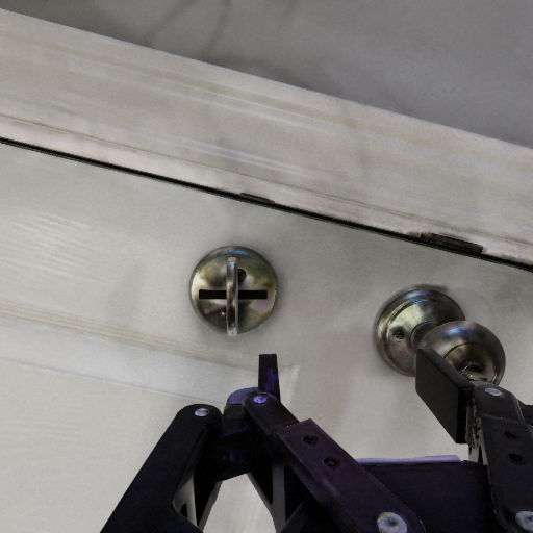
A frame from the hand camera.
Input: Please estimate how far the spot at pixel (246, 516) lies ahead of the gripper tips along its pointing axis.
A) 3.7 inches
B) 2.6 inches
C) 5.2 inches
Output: A)
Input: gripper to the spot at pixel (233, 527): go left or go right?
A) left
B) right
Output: A)
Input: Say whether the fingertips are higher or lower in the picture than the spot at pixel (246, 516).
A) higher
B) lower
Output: A)
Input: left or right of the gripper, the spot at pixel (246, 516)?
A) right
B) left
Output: B)
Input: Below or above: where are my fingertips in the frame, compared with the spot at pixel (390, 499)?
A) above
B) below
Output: A)
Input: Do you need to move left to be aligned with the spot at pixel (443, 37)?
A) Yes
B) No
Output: B)
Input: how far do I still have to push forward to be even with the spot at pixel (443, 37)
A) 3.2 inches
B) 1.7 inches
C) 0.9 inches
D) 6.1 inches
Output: A)
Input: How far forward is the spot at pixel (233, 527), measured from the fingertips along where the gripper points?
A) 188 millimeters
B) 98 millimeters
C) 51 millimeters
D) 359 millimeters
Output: B)
